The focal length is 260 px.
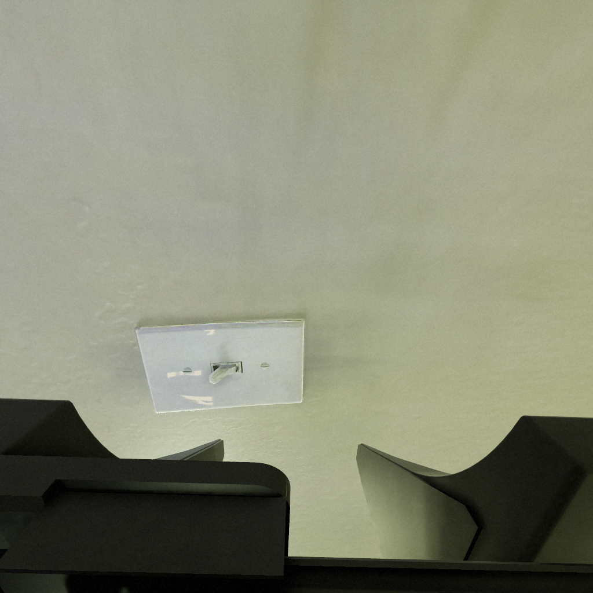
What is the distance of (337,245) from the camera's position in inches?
7.29

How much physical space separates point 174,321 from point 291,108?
0.160 m

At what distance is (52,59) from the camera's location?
135 millimetres

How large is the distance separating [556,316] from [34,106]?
0.396 metres

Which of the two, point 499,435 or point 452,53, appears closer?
point 452,53

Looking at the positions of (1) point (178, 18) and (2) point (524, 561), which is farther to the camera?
(1) point (178, 18)

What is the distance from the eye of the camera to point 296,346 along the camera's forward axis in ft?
0.680

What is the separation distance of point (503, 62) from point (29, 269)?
319 millimetres

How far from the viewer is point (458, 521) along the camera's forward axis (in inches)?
2.45

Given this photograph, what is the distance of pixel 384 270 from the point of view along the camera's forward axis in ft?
0.643

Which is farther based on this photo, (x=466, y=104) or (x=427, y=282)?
(x=427, y=282)

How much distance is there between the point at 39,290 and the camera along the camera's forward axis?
175mm

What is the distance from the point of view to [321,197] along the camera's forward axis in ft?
0.566

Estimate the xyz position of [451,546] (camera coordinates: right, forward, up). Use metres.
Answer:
(0.038, 0.065, -0.062)

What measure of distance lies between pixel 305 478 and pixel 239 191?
28.1cm

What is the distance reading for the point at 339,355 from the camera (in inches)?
8.65

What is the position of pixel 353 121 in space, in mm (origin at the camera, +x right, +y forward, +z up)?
(35, 159, 106)
